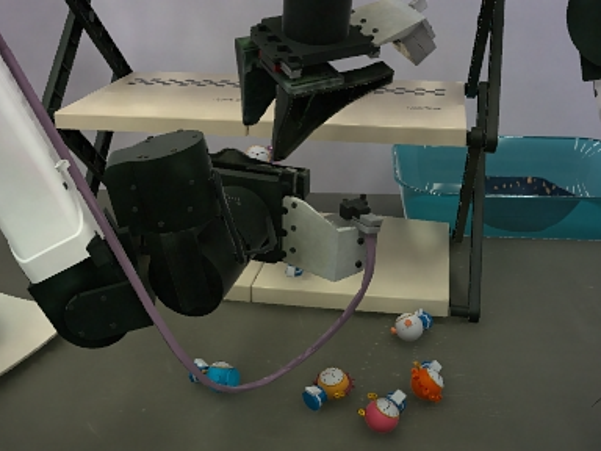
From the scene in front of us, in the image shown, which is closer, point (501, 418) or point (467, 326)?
point (501, 418)

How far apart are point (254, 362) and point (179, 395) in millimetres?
92

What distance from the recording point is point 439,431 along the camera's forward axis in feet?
2.171

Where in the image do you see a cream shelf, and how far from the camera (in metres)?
(412, 252), 0.942 metres

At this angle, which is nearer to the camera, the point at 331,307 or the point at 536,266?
the point at 331,307

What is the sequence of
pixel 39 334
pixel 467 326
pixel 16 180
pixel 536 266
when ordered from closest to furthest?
pixel 16 180 → pixel 39 334 → pixel 467 326 → pixel 536 266

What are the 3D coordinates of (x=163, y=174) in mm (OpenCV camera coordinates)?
(-87, -32, 458)

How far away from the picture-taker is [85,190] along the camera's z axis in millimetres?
461

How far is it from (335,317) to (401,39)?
1.139 ft

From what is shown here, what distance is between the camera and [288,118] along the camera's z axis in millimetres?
618

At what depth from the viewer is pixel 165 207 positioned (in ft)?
1.535

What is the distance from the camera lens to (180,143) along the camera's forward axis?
474mm

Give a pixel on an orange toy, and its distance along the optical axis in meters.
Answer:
[429,387], 0.687 meters

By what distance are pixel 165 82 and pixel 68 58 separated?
0.439 ft

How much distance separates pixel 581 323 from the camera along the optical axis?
0.840 meters

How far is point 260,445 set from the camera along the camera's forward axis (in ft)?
2.099

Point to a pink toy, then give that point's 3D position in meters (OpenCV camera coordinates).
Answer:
(387, 418), at (0.076, 0.170, 0.643)

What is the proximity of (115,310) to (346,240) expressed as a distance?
0.184m

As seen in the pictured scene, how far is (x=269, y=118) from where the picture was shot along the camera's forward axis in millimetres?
788

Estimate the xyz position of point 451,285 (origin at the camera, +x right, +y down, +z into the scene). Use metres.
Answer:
(0.189, 0.076, 0.923)
